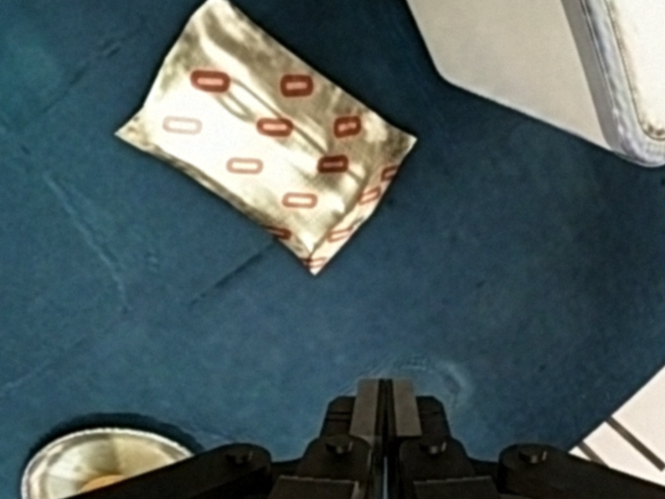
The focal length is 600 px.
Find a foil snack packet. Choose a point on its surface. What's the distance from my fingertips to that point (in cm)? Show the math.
Where the fingertips would meet: at (385, 423), depth ~ 14.2 cm
Foil snack packet: at (227, 133), depth ~ 31.4 cm
Forward = object depth - fingertip depth = 31.4 - 14.2 = 17.2 cm
Right of the fingertips ~ -7.9 cm
Down from the fingertips ~ -8.0 cm
Distance = sqrt(forward**2 + right**2 + down**2) = sqrt(17.2**2 + (-7.9)**2 + (-8.0)**2) = 20.5 cm
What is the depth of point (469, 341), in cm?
43.3
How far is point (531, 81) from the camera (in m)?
0.253
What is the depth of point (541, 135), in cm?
40.6
